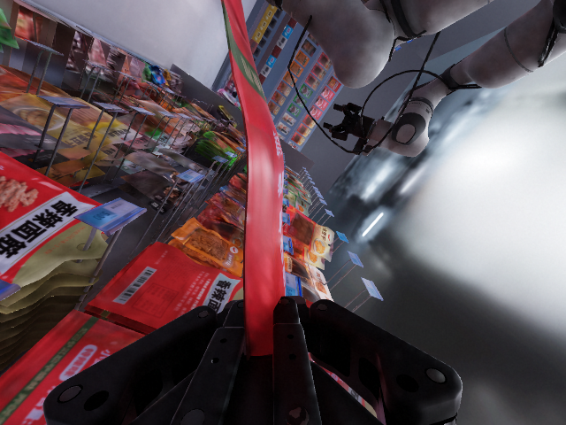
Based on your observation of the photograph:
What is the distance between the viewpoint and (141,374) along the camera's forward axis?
0.263ft

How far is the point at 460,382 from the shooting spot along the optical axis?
66mm

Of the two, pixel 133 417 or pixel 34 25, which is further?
pixel 34 25

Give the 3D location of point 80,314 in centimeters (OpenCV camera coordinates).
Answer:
(-27.1, 13.7, 29.5)

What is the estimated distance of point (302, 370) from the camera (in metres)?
0.07

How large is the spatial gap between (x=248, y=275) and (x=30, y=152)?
0.79 metres

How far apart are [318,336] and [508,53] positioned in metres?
0.67

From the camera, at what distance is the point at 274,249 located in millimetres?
102

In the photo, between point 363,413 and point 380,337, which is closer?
point 363,413

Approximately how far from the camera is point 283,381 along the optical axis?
0.06 meters

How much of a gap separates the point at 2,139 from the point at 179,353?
707 millimetres

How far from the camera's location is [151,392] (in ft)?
0.29

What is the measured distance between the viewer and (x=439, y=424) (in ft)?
0.21

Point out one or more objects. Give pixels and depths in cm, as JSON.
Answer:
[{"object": "large red packet", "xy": [261, 282], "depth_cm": 9.0}]

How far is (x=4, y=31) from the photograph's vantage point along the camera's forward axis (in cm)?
85.7

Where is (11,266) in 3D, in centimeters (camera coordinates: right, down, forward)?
(-33.7, 6.8, 27.4)

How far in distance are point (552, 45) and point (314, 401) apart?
25.87 inches

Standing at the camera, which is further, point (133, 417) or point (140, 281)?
point (140, 281)
